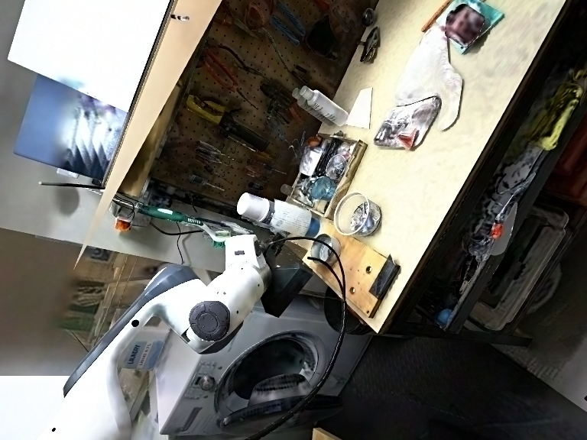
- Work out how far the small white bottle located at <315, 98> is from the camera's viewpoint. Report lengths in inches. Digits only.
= 35.3
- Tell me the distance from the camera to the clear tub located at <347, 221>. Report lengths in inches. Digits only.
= 32.4
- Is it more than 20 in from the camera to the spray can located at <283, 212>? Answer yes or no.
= Yes.
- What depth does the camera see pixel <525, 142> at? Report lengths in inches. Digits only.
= 27.3
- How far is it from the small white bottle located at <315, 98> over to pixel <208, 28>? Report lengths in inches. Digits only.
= 14.1
